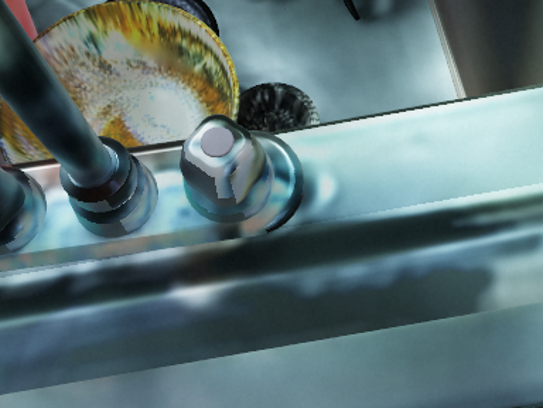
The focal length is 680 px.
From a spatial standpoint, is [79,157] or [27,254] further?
[27,254]

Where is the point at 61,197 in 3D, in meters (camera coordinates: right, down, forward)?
(-0.092, -0.003, 0.294)

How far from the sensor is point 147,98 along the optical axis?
0.533 m

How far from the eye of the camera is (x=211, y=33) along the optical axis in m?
0.487

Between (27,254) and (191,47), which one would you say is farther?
(191,47)

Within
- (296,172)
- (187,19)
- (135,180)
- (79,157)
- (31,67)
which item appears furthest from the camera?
(187,19)

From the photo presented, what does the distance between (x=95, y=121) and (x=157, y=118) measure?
5.0 centimetres

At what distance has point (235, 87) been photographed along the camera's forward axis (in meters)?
0.470

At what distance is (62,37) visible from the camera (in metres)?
0.508

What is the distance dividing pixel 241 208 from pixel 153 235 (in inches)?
1.58

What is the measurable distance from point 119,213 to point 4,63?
0.332 feet

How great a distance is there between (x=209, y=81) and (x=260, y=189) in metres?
0.257

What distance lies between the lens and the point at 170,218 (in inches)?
11.30

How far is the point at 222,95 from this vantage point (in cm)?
50.4

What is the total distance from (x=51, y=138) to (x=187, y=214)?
0.262 feet

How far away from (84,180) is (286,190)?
0.278 ft

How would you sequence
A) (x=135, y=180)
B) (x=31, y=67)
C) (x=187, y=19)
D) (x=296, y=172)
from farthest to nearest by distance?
(x=187, y=19)
(x=296, y=172)
(x=135, y=180)
(x=31, y=67)

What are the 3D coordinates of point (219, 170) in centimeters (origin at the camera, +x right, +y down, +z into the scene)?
(-1.9, -1.2, 24.9)

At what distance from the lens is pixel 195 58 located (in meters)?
0.519

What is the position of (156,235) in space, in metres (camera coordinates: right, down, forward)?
(-0.049, 0.013, 0.285)

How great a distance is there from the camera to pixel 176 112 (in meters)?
0.527

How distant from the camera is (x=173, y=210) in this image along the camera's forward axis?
0.288 m
